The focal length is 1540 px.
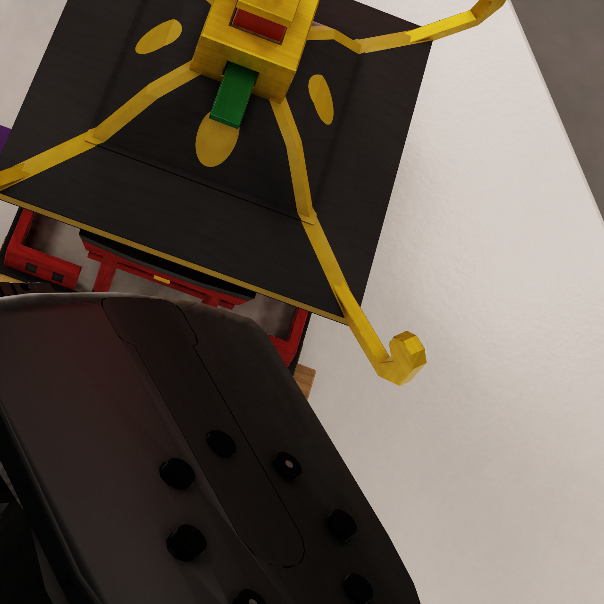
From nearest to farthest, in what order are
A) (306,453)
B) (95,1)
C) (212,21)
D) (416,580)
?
(306,453), (212,21), (95,1), (416,580)

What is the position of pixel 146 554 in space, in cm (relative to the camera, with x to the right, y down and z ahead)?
(-2.5, 4.1, 24.8)

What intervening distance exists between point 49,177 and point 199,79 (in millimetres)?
58

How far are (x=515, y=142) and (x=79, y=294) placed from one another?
489 mm

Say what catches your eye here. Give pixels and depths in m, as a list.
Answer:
- green bar (235, 99): 0.485 m

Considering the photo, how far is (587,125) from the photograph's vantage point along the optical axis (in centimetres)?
181.5

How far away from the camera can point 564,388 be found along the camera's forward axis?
692 millimetres

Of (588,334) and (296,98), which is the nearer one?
(296,98)

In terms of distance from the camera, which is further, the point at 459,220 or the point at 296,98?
the point at 459,220

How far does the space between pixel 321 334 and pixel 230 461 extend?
15.71 inches

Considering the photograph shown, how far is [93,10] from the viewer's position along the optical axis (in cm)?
53.0

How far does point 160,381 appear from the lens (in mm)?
277

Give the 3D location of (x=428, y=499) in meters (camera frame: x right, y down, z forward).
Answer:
(0.054, 0.083, 0.650)

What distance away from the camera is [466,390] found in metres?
0.678

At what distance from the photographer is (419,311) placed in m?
0.690

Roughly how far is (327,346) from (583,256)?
14.1cm

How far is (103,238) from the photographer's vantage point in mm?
523

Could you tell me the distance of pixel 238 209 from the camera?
506mm
